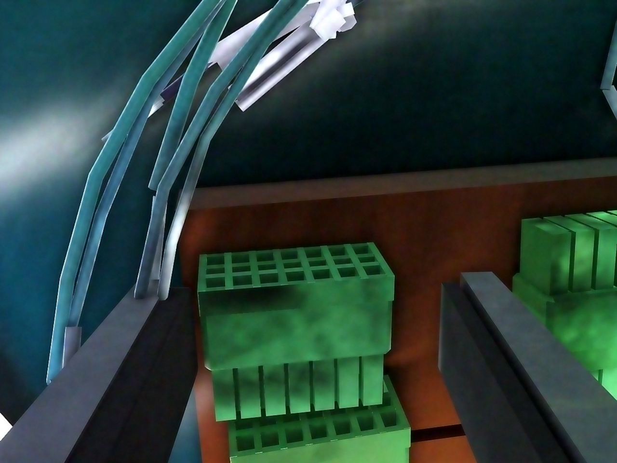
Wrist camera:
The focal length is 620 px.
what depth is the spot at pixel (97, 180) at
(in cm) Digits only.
7.1
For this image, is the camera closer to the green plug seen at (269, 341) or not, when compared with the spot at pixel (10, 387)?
Yep
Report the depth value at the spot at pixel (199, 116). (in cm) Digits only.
7.2
